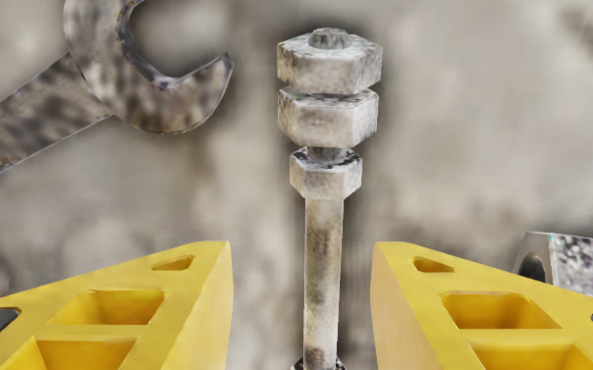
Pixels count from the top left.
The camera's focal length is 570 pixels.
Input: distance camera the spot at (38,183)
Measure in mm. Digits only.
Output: 102
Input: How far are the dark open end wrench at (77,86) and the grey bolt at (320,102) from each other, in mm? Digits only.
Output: 39
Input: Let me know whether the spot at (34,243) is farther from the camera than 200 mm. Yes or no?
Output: no
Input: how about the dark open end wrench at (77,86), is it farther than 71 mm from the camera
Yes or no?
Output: yes
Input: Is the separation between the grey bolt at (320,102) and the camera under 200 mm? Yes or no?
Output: yes
